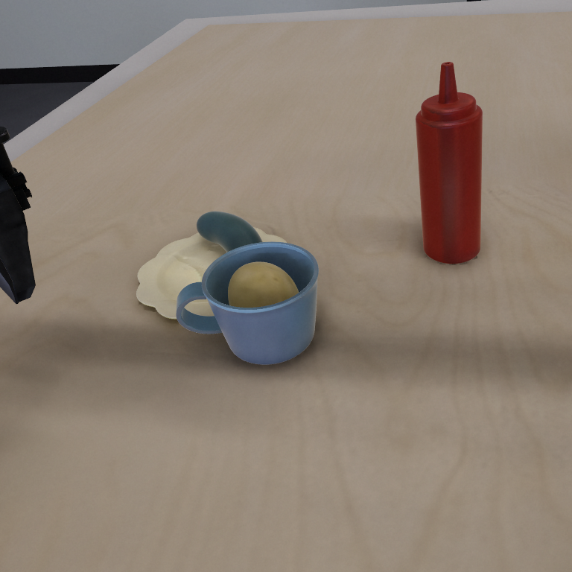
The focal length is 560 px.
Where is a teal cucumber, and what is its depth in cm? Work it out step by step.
Pixel: (223, 223)
Edges: (221, 245), (238, 216)
Apparent size = sqrt((238 - 221)^2 + (245 - 216)^2) = 34 px
Real size ≈ 2.1 cm
Depth = focal length * real size / apparent size = 560 * 2.1 / 34 = 34.6 cm
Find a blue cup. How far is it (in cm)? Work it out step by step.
Pixel: (284, 328)
Edges: (177, 297), (316, 306)
Apparent size = sqrt((316 - 177)^2 + (306 - 297)^2) = 139 px
Real size ≈ 6.8 cm
Depth = focal length * real size / apparent size = 560 * 6.8 / 139 = 27.4 cm
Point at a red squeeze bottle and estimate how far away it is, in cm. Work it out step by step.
Pixel: (457, 170)
Edges: (449, 62), (449, 263)
Apparent size = 263 - 62 = 201 px
Real size ≈ 11.1 cm
Depth = focal length * real size / apparent size = 560 * 11.1 / 201 = 30.9 cm
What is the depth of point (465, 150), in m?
0.290
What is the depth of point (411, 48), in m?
0.720
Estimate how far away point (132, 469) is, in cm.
23.8
